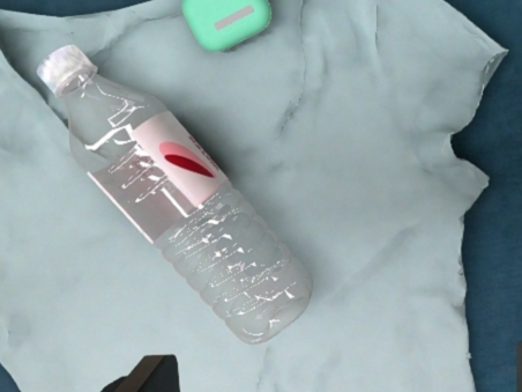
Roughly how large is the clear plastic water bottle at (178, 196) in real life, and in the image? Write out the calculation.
True size ~ 21.0 cm
Edge pixels: (68, 77), (293, 321)
Size in pixels = sqrt((293 - 68)**2 + (321 - 77)**2) = 332 px
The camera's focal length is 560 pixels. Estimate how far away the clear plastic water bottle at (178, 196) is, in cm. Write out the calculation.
Distance from the camera = focal length * true size / size in pixels = 560 * 21.0 / 332 = 35.4 cm
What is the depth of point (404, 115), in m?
0.396
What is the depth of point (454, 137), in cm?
40.5
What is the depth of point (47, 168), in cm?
40.2
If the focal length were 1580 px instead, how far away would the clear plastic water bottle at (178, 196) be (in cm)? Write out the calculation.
Distance from the camera = focal length * true size / size in pixels = 1580 * 21.0 / 332 = 99.9 cm
